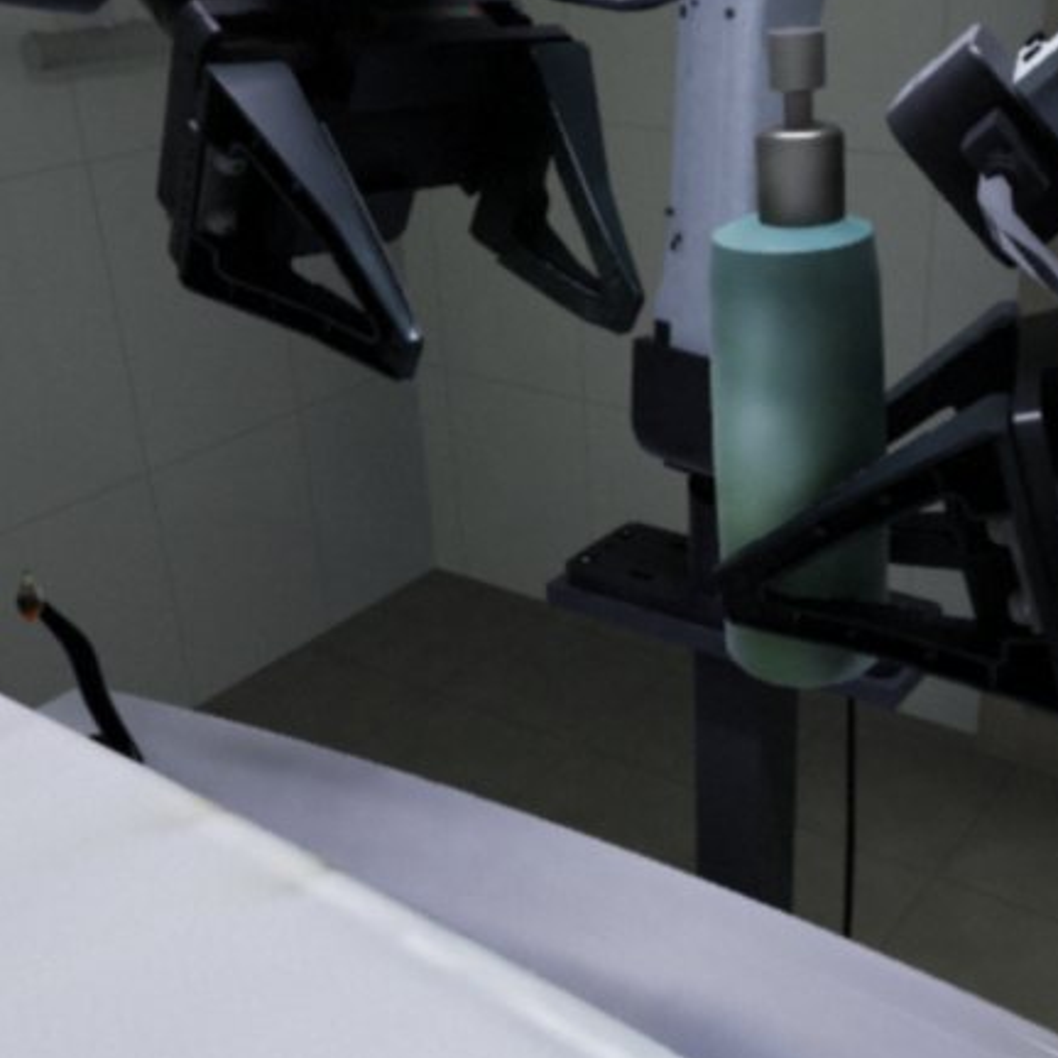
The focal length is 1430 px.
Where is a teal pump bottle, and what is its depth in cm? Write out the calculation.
Pixel: (804, 383)
Endpoints: (792, 228), (802, 511)
Size in the image = sqrt((802 - 792)^2 + (511 - 228)^2) = 283 px
True size: about 6.2 cm
Depth = focal length * true size / size in the image = 1430 * 6.2 / 283 = 31.3 cm
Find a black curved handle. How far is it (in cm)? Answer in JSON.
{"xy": [101, 716], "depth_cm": 80.0}
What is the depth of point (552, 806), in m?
2.088
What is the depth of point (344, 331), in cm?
36.9
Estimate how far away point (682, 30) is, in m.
0.623
